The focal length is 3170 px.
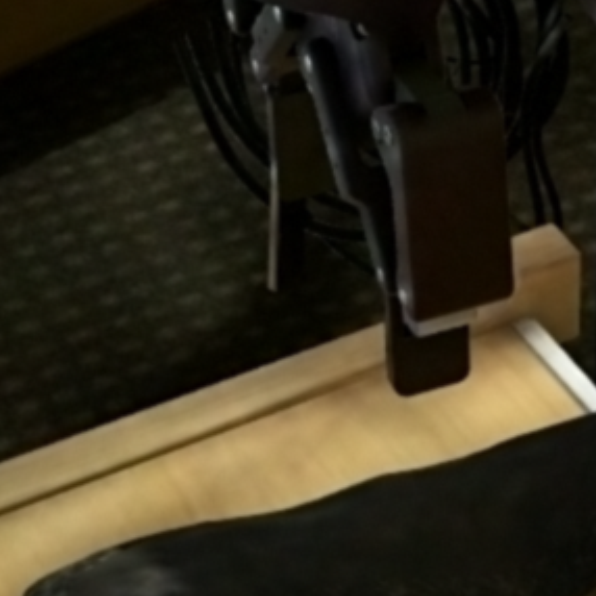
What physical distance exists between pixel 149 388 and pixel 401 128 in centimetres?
132.4

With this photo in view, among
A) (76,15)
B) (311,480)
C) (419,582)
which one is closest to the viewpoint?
(419,582)

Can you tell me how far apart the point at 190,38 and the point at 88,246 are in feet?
2.742

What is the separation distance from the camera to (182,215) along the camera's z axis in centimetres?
221.4

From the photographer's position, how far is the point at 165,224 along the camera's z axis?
2.207 m

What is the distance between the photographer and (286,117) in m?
0.892

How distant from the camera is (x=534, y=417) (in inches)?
39.78

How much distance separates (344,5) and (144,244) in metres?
1.420

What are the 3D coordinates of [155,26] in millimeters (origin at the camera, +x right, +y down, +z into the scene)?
(-108, -205, 2389)

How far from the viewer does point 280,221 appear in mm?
1300

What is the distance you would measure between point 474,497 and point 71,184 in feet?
4.321

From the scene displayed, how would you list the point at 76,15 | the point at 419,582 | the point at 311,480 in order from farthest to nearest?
1. the point at 76,15
2. the point at 311,480
3. the point at 419,582

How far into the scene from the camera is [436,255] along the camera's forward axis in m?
0.783

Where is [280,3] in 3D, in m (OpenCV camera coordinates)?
(-0.004, -0.073, 0.782)

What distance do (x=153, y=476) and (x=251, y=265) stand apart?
1.175 m

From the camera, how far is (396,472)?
0.974 m

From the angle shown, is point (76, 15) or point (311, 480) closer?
point (311, 480)

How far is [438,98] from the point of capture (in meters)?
0.771

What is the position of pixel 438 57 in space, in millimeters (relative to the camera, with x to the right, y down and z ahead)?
(35, -60, 790)

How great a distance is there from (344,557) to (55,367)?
1.183 meters

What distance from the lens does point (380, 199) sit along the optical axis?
2.652 ft

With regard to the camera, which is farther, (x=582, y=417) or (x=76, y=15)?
(x=76, y=15)
